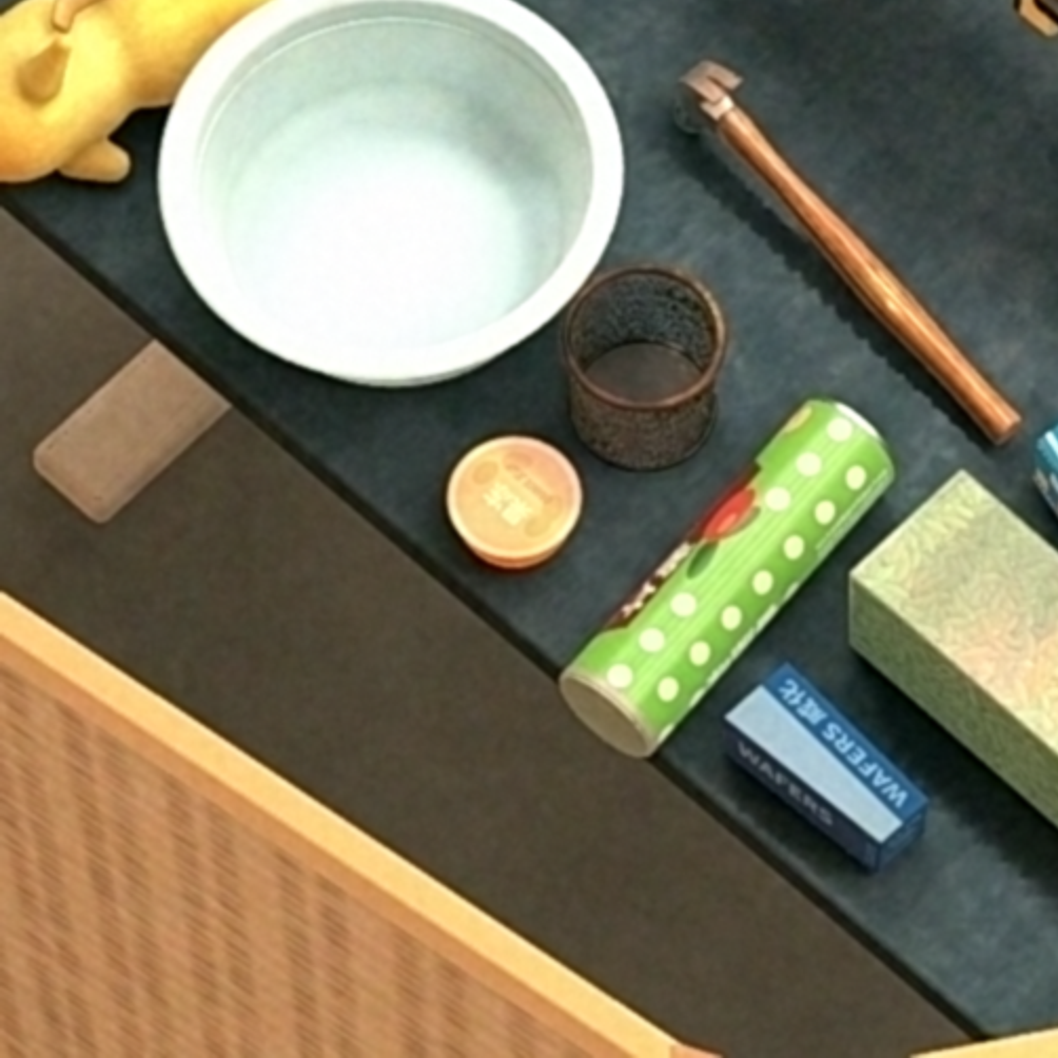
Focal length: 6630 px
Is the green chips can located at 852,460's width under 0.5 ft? Yes
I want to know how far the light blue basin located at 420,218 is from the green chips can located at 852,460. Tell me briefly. It's about 1.1 ft.
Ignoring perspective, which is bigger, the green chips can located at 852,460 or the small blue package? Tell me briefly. The green chips can is the bigger object.
